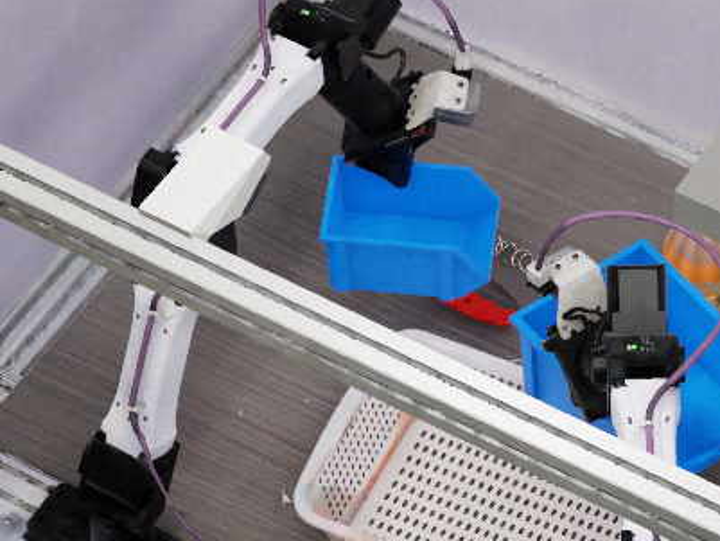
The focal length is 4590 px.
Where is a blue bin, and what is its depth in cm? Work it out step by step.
Location: (464, 263)
Endpoints: (321, 221), (495, 237)
Apparent size = sqrt((495 - 321)^2 + (237 - 221)^2) = 175 px
Actual size: about 18.7 cm
Depth = focal length * actual size / apparent size = 4590 * 18.7 / 175 = 490.5 cm
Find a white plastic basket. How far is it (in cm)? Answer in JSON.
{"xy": [395, 443], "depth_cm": 473.8}
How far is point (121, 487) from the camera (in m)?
4.55
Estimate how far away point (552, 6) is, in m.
5.01
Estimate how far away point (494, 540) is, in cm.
467.7
